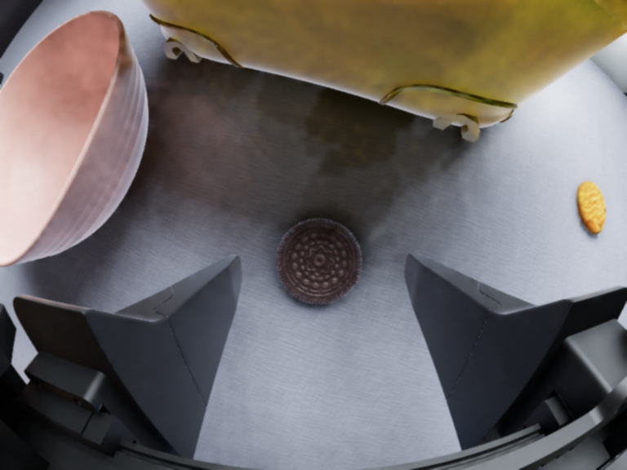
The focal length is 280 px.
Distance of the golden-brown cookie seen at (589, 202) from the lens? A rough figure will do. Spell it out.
Fourteen centimetres.
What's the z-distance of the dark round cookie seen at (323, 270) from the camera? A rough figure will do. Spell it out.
Fourteen centimetres.
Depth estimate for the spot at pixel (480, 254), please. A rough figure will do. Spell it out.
Fifteen centimetres.
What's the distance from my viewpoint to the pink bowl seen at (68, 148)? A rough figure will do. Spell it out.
Fifteen centimetres.
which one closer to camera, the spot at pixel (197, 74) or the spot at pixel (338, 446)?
The spot at pixel (338, 446).
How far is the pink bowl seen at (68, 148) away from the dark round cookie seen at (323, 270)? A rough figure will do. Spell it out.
Twenty-one centimetres.
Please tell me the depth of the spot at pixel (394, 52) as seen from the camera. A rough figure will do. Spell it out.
Nine centimetres.
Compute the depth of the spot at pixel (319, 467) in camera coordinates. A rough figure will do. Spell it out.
Thirteen centimetres.
